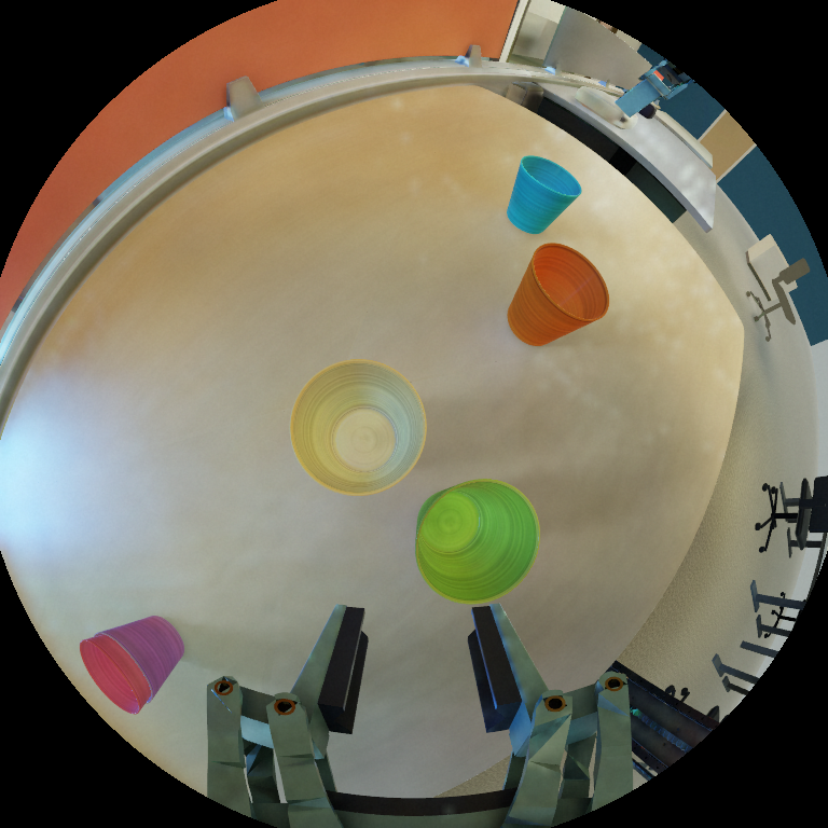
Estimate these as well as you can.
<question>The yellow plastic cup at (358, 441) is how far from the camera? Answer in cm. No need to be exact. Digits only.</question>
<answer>24</answer>
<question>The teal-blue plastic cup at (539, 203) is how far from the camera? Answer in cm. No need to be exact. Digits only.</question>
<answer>25</answer>
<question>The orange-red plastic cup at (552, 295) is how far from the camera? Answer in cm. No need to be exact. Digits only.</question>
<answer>27</answer>
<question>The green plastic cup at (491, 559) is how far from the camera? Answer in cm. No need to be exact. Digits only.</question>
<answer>19</answer>
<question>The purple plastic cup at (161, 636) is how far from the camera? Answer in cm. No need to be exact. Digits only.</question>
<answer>15</answer>
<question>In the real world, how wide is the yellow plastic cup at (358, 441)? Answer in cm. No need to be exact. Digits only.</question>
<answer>8</answer>
